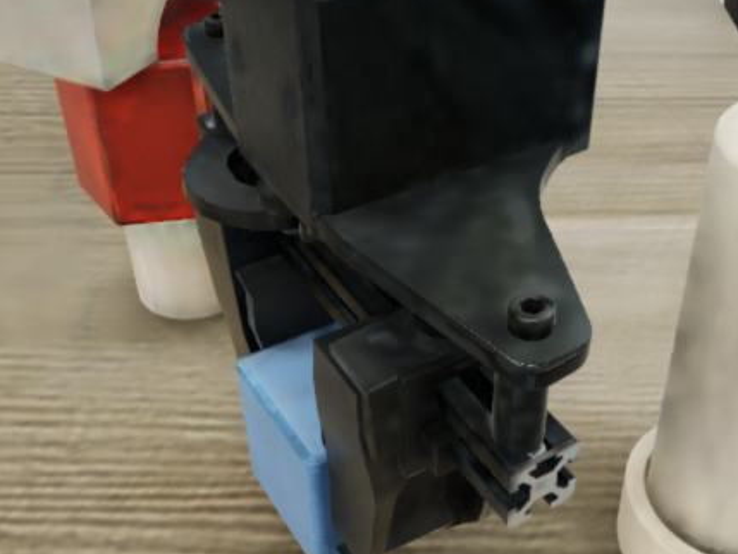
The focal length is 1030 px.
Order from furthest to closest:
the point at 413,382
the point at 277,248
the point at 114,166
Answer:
1. the point at 114,166
2. the point at 277,248
3. the point at 413,382

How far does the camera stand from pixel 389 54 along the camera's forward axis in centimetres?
12.5

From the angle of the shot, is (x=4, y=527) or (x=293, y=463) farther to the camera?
(x=4, y=527)

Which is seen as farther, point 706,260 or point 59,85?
point 59,85

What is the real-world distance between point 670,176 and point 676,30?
10.4 centimetres

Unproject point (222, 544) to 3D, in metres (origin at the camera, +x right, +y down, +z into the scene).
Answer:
(-0.028, 0.052, 0.203)

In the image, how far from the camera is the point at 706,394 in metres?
0.164

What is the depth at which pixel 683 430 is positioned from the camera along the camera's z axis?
0.172m

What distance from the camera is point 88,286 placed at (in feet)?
0.883

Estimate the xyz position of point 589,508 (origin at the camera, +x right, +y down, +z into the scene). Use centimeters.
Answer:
(4.4, 4.7, 20.6)

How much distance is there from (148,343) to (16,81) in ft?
0.509

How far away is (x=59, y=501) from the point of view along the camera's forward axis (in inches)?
8.40

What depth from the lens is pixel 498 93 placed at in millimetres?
137

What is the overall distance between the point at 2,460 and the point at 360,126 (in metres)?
0.134

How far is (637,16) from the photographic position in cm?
39.1

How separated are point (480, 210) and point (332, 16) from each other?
3.3 cm

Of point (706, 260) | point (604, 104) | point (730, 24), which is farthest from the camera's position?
point (730, 24)

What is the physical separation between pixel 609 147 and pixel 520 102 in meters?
0.185

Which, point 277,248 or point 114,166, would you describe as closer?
point 277,248

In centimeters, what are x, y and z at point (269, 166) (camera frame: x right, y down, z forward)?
(-1.4, -1.6, 14.4)

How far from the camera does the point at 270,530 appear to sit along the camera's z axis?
0.205 m

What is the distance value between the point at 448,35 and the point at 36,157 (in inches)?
8.80

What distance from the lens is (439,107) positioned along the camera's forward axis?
133 mm
